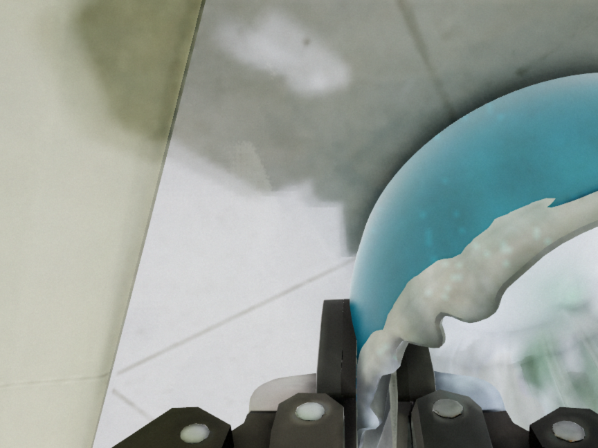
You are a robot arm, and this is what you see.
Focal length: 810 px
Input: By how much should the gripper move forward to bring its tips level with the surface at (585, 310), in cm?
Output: 3.5 centimeters along the approach axis.
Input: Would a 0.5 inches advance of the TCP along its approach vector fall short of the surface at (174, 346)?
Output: Yes
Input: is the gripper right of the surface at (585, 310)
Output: No
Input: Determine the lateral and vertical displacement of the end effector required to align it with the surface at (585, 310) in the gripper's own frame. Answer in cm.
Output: Go 5.8 centimeters right and 1.2 centimeters down.
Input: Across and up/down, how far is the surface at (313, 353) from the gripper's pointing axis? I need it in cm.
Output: It's 1.4 centimeters left and 2.6 centimeters down in the gripper's frame.
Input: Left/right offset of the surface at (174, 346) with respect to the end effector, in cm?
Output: Estimate: 4.9 centimeters left.
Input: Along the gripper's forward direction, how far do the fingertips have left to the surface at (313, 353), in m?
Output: 0.036 meters along the approach axis.
